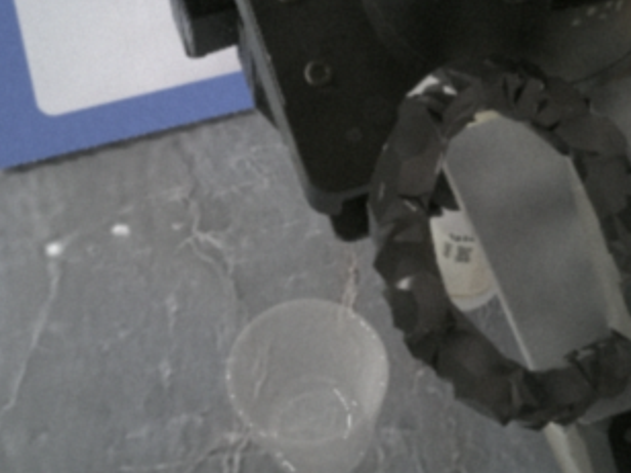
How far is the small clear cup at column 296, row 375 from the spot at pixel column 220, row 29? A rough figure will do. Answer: 12 cm.
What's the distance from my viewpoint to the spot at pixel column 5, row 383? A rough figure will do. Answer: 68 cm.
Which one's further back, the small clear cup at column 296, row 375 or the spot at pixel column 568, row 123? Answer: The small clear cup at column 296, row 375.
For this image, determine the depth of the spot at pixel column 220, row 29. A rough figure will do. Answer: 59 cm.
